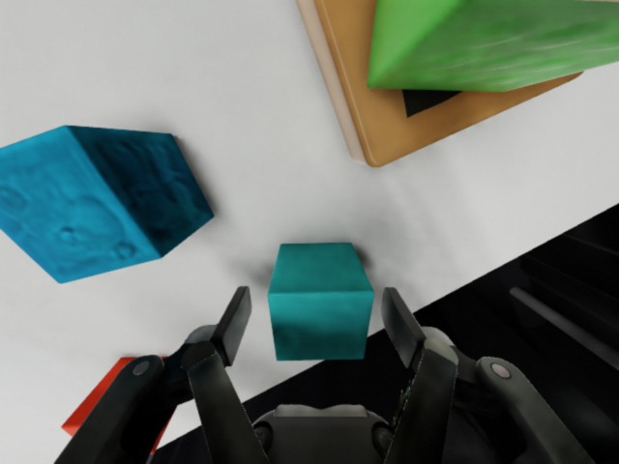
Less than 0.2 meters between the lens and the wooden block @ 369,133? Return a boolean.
True

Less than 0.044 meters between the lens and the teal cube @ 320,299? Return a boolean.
False

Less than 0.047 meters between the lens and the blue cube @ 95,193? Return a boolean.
False

